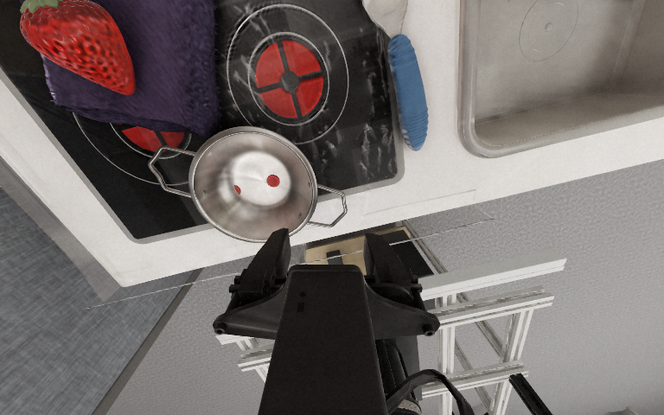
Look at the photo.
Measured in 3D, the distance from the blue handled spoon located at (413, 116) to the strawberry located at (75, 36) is 201 millimetres.
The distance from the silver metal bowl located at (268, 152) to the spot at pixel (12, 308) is 305 millimetres.
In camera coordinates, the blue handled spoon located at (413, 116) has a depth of 169 millimetres.
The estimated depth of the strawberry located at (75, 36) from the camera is 108 millimetres.
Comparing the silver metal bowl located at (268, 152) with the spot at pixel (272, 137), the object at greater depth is the silver metal bowl located at (268, 152).
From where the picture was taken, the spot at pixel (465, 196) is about 225 millimetres away.
